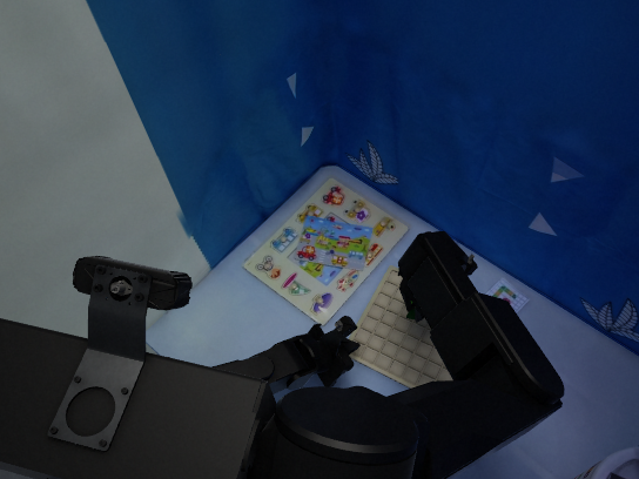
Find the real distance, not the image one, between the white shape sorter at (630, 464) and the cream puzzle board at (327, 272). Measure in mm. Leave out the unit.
634
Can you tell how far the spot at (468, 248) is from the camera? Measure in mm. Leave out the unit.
1281
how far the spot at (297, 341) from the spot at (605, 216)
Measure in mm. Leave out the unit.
545
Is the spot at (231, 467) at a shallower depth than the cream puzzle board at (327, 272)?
yes
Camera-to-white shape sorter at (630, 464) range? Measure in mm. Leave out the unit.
837
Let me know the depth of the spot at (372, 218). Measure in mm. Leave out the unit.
1308
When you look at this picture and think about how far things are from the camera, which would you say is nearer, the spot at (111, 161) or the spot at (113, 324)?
spot at (113, 324)
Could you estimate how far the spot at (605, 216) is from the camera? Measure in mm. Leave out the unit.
955
